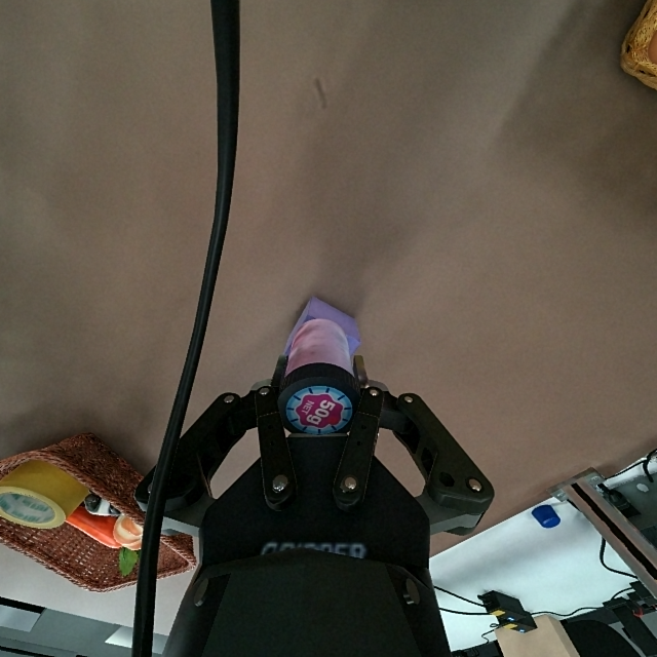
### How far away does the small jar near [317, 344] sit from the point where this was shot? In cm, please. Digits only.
16

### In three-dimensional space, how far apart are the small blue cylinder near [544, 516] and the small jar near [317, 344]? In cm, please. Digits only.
63

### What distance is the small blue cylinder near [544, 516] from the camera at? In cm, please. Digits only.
45

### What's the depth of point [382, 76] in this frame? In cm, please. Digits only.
19

